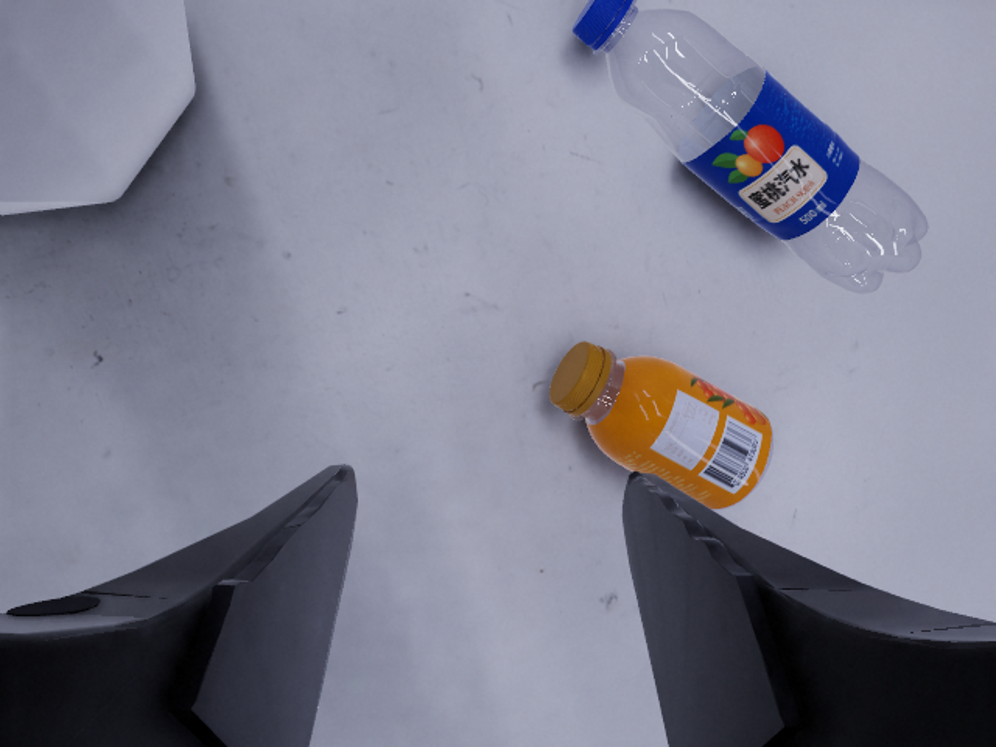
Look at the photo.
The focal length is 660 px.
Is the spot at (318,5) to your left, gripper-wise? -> yes
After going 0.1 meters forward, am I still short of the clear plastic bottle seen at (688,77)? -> yes
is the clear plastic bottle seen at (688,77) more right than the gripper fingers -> yes
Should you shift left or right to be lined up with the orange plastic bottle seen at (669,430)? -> right
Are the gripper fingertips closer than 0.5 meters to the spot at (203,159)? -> yes
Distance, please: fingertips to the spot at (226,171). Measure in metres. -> 0.253 meters
